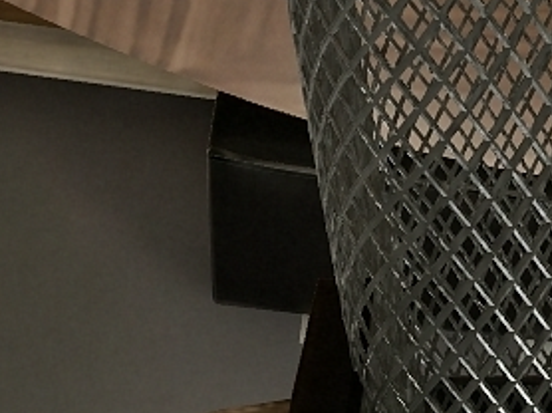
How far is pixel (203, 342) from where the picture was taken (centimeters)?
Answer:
~183.7 centimeters.
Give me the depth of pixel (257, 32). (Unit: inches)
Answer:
~11.9 inches.
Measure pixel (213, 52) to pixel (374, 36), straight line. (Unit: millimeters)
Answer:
~207 millimeters.
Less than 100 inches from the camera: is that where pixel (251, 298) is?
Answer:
Yes.
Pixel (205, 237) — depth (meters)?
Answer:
~1.913 meters.
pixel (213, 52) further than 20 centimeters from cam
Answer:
Yes.
